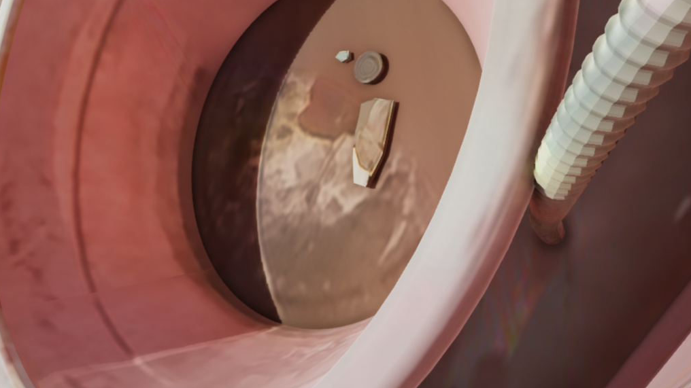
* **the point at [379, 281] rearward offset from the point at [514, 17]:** 21.5 cm
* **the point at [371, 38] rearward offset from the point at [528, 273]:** 9.0 cm
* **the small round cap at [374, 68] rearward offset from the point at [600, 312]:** 10.2 cm
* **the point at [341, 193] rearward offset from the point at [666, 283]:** 12.5 cm
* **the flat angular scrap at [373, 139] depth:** 36.2 cm
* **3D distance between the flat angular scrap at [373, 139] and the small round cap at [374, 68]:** 6.2 cm
